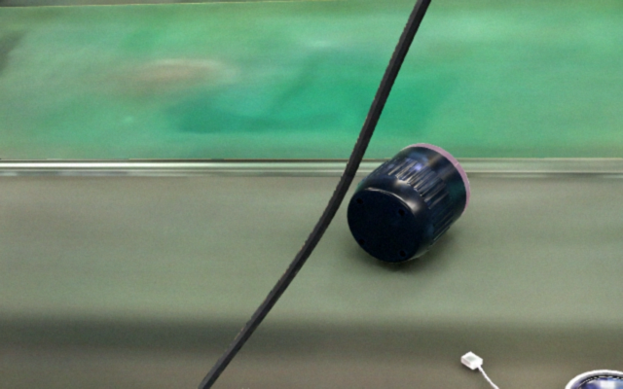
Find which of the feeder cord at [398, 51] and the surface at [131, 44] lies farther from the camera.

The surface at [131, 44].

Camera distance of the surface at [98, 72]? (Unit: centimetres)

Roughly 92.3 cm.

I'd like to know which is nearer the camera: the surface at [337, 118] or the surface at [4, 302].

The surface at [4, 302].

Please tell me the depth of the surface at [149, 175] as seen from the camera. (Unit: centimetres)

Roughly 74.0 cm.

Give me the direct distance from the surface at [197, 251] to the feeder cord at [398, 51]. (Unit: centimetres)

Roughly 41.4 cm.

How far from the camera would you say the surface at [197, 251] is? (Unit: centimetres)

Roughly 64.1 cm.

